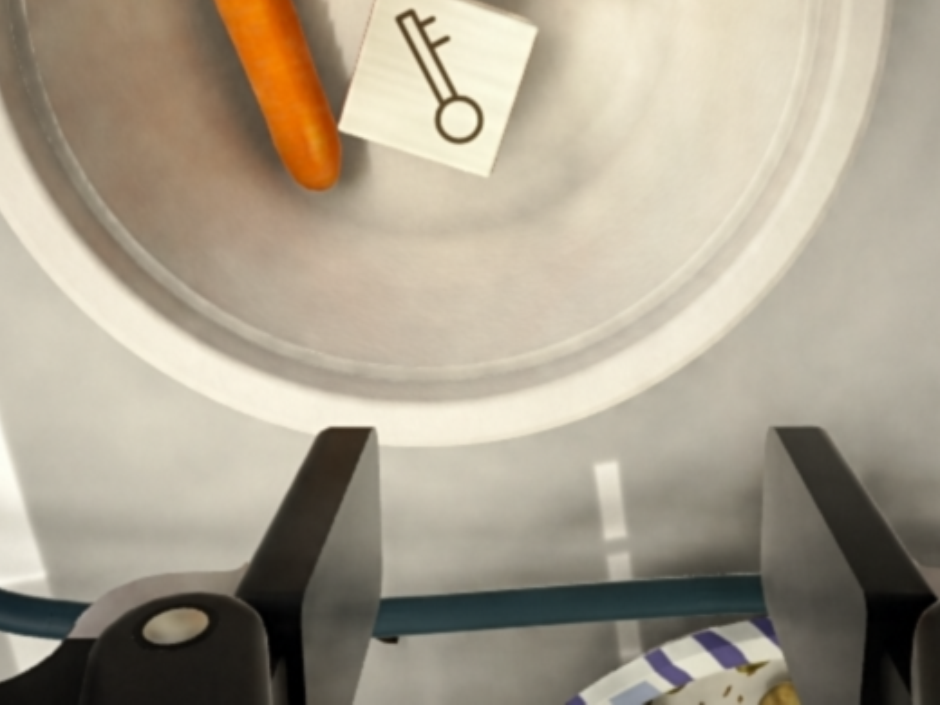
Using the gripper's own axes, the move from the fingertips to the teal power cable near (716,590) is 3.4 cm right, 6.9 cm down and 9.5 cm forward.
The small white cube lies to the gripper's left.
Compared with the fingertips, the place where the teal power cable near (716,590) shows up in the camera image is lower.
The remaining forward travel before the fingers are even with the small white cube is 8.9 cm.
